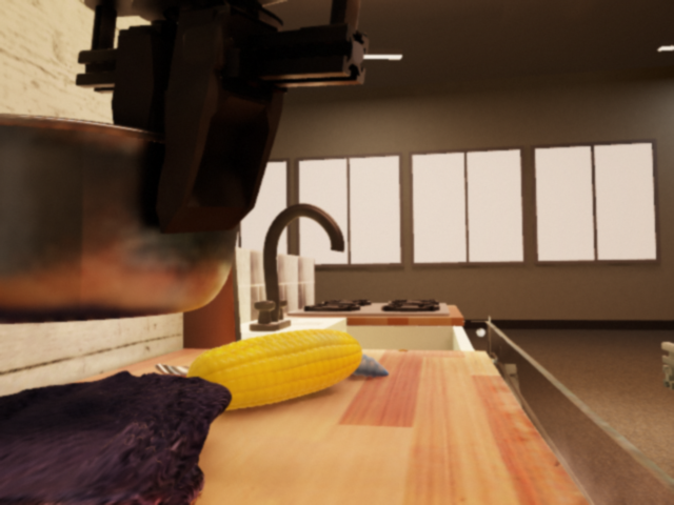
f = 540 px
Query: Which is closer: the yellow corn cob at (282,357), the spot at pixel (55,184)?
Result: the spot at pixel (55,184)
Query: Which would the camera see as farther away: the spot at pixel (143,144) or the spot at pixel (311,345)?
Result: the spot at pixel (311,345)
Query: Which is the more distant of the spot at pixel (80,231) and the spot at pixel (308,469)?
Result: the spot at pixel (308,469)
